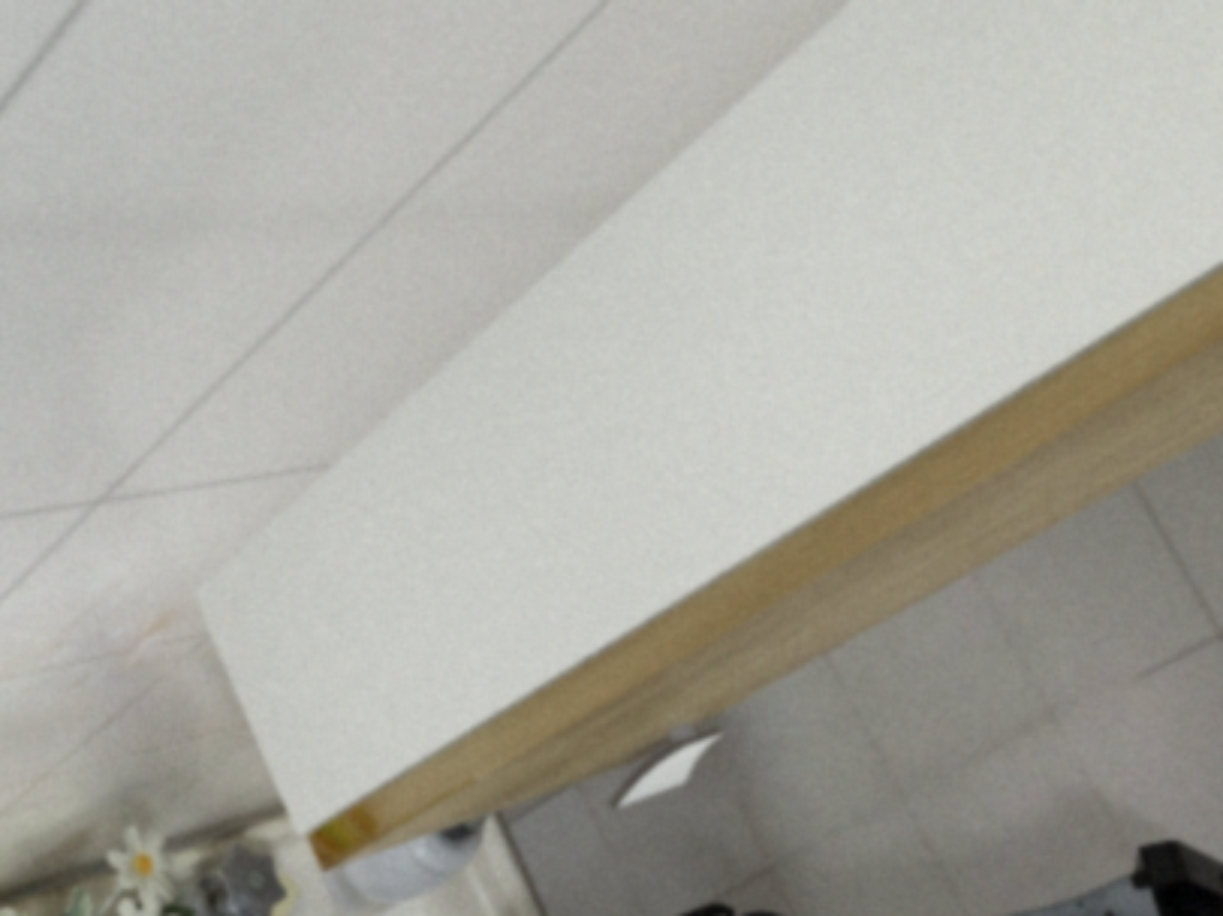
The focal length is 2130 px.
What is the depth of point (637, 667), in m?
0.725
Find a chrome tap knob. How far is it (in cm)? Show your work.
Pixel: (236, 893)
Endpoints: (211, 872), (283, 898)
Apparent size = √((283 − 211)² + (898 − 872)²) = 77 px
True size ≈ 4.8 cm
Distance from the camera = focal length × true size / apparent size = 2130 × 4.8 / 77 = 132.8 cm
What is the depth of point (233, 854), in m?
1.270
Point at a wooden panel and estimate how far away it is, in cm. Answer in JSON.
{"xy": [953, 513], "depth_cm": 66.8}
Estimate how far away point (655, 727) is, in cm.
88.7
